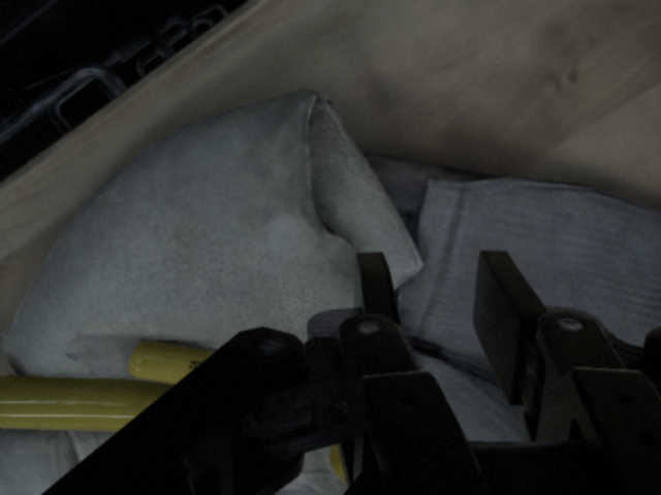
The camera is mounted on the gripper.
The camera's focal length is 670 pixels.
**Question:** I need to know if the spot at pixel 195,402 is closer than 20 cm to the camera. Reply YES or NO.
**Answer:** YES.

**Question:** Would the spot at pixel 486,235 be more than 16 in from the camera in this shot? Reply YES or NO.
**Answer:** NO.

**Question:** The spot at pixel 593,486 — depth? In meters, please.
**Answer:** The spot at pixel 593,486 sits about 0.090 m away.

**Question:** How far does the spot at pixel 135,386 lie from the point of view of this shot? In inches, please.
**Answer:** The camera is 10.3 in from the spot at pixel 135,386.

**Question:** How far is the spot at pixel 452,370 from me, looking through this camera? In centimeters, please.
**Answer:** Its depth is about 25.3 cm.

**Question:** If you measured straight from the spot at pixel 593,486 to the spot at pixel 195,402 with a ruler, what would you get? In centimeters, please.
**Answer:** Close to 5.8 cm.

